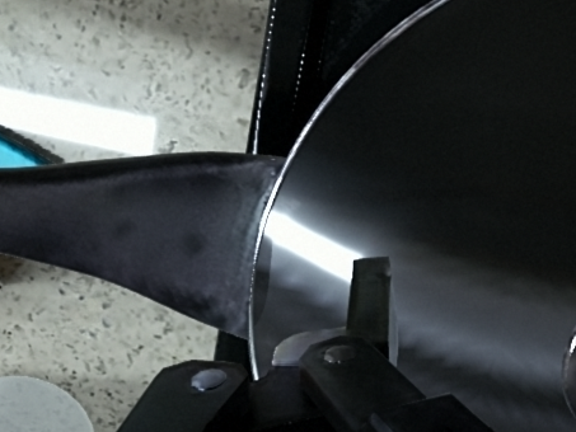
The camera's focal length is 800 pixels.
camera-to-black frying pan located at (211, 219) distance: 27 cm.
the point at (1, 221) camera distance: 27 cm.
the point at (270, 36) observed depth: 31 cm.
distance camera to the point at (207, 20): 37 cm.
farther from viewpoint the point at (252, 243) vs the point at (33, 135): The point at (33, 135).
